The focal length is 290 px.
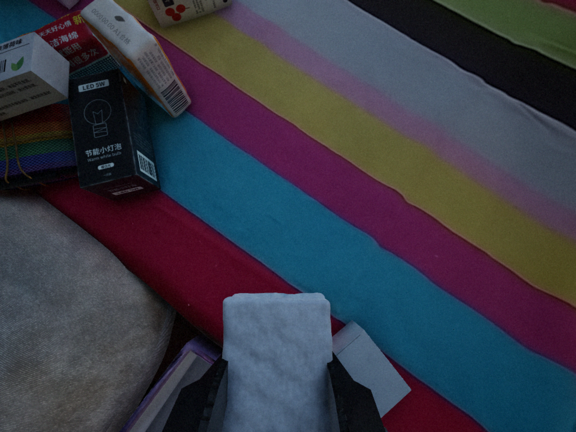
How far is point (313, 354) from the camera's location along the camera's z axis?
0.396 feet

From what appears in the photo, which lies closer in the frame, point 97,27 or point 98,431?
point 97,27

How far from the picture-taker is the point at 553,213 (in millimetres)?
229

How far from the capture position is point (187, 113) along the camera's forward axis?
0.803 feet

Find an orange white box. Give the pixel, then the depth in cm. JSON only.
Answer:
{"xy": [144, 50], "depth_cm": 17.7}

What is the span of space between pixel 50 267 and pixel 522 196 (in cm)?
35.7

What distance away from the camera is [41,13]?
0.859 ft

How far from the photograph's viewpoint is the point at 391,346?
0.21 meters

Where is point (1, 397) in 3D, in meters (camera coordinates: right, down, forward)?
(-0.164, 0.104, 0.166)

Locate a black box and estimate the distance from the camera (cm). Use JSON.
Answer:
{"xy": [102, 122], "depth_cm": 20.2}

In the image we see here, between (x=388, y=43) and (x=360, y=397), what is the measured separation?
27.8 centimetres

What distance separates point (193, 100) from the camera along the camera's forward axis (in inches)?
9.72

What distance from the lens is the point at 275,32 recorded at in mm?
257

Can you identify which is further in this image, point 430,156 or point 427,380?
point 430,156

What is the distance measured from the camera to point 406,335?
0.697 ft

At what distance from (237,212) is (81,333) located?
0.431 ft

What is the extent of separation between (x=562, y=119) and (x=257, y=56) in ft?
0.86

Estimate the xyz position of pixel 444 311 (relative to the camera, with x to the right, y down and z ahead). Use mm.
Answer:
(117, 71, 216)

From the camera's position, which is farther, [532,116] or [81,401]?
[532,116]
